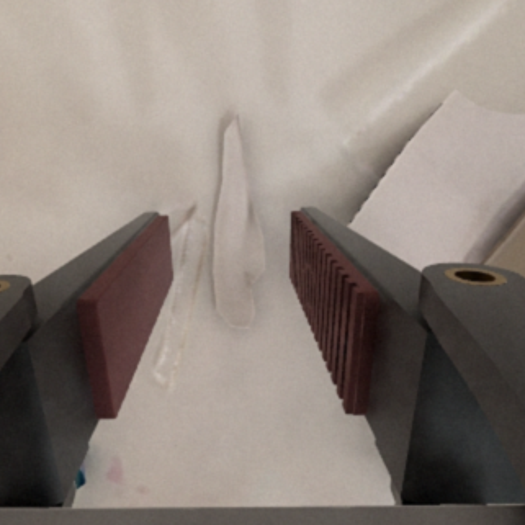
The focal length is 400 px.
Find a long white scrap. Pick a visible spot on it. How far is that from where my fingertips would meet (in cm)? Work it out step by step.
Where the fingertips would meet: pixel (230, 246), depth ≈ 12.4 cm
Long white scrap: pixel (239, 216), depth ≈ 14.9 cm
Ahead = object depth - fingertip depth = 14.9 - 12.4 = 2.5 cm
Right of the fingertips ≈ 0.4 cm
Down from the fingertips ≈ -1.4 cm
Total distance = √(ahead² + right² + down²) = √(2.5² + 0.4² + (-1.4)²) = 2.9 cm
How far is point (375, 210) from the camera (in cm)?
13.7
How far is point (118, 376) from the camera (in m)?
0.067
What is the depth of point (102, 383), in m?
0.062
